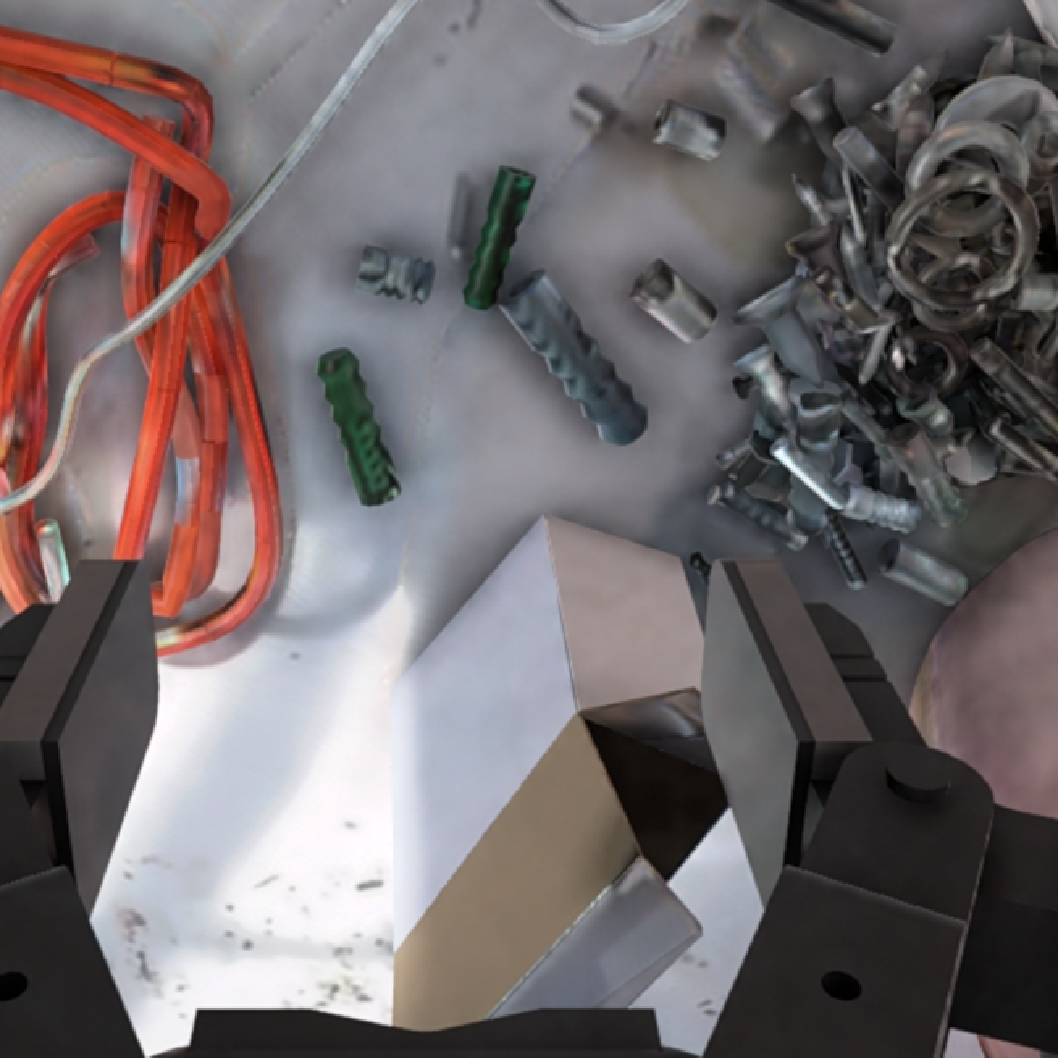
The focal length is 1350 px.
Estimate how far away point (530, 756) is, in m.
0.239
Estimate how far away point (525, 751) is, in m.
0.242
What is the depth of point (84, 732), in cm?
12.6
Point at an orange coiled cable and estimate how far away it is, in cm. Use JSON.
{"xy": [194, 201], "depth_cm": 27.4}
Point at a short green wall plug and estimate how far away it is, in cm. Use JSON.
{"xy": [499, 238], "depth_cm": 27.7}
